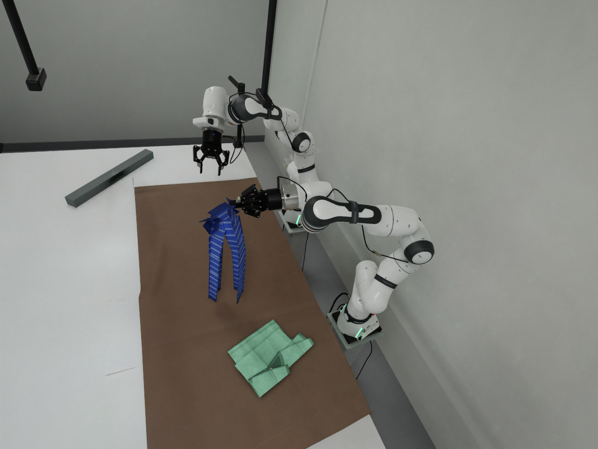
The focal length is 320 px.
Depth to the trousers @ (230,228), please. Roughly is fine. approximately 48 in
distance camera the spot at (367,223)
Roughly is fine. approximately 41 in
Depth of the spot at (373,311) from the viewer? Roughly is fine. approximately 53 in
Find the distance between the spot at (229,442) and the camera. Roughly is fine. approximately 44 in
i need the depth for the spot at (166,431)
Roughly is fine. approximately 43 in
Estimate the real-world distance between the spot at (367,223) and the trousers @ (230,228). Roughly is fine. approximately 20 in
